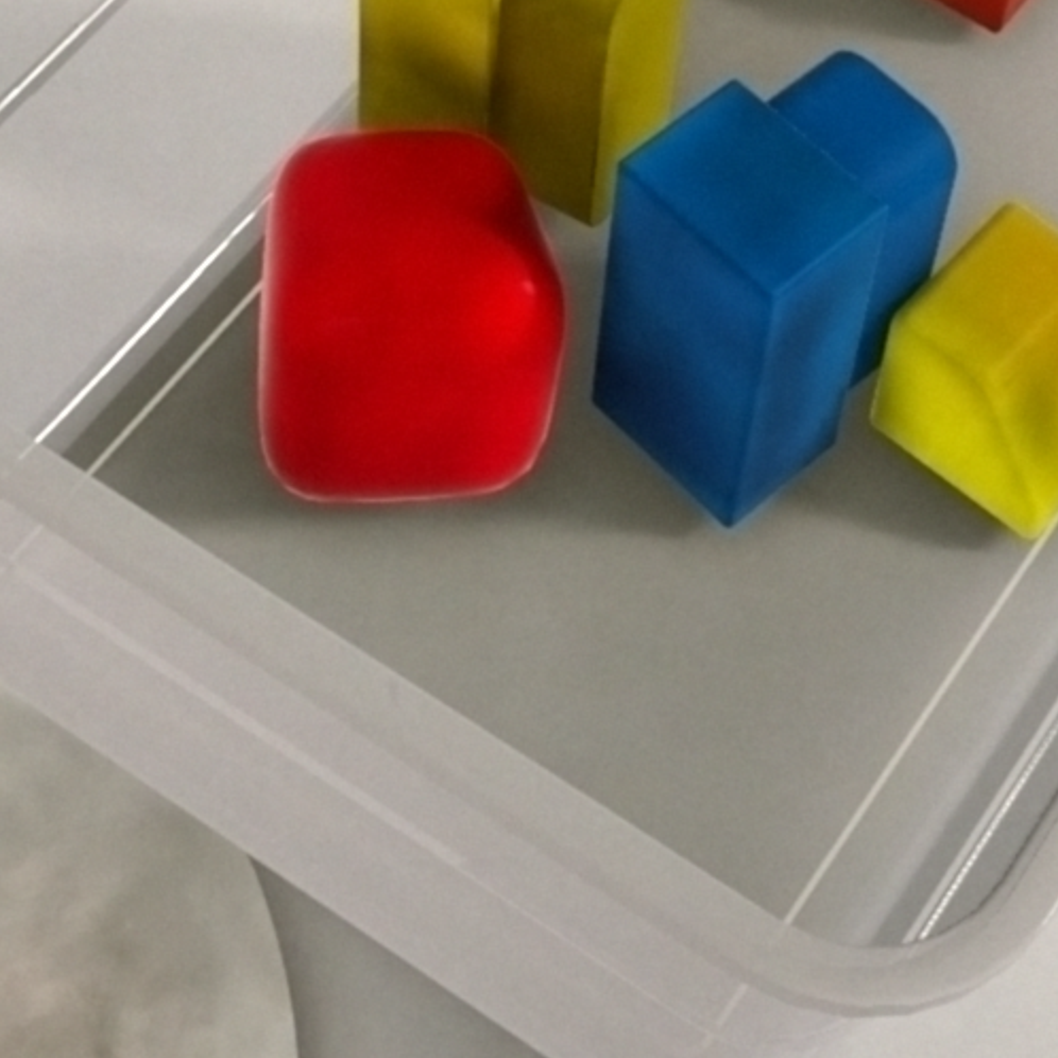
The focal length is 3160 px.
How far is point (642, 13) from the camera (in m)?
0.481
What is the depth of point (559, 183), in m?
0.503
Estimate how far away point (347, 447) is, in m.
0.463
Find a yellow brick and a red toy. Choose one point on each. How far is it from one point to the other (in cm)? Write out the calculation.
Yellow brick: at (1003, 372), depth ≈ 46.9 cm
Red toy: at (402, 266), depth ≈ 44.9 cm
Gap across the image ≈ 9.0 cm
Depth gap = 46.9 - 44.9 = 2.0 cm
Straight-line distance = √(gap across the image² + depth gap²) = √(9.0² + 2.0²) = 9.2 cm
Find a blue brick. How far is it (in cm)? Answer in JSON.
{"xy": [831, 247], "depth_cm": 43.9}
